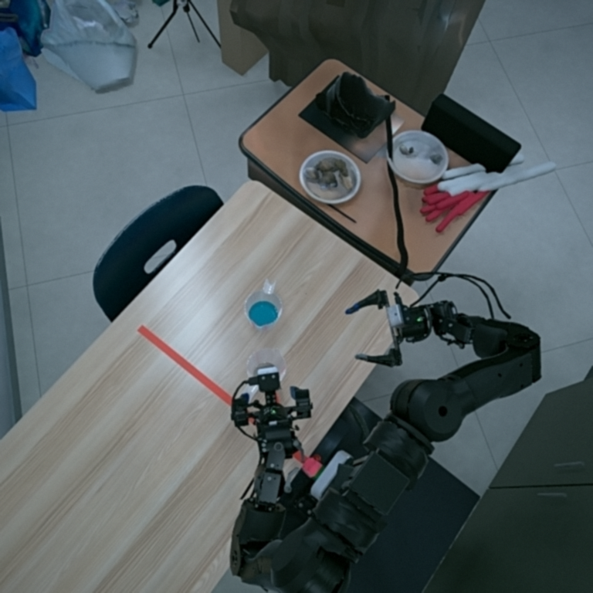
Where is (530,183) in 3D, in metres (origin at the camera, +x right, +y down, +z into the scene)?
(1.087, -0.527, 2.519)

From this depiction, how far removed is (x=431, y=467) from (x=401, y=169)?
34.10 inches

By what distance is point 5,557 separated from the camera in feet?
3.908

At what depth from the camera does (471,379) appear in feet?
2.909

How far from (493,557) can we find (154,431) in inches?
41.14

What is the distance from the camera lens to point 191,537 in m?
1.229

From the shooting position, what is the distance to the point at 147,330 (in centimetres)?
138.8

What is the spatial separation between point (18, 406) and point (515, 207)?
2233mm

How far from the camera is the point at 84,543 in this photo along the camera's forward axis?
47.67 inches

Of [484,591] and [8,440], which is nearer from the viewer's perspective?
[8,440]

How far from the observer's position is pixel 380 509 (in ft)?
2.514

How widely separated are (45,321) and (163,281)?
0.961m

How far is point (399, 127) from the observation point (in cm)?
165.2

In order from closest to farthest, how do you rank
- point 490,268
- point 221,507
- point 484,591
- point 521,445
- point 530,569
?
point 221,507, point 530,569, point 484,591, point 521,445, point 490,268

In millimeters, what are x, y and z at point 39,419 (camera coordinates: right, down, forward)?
(-615, 295, 1296)

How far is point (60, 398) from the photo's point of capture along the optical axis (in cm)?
131.6

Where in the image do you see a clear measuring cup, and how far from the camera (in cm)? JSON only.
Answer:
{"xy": [271, 305], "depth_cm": 140.4}

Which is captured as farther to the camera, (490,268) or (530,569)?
(490,268)
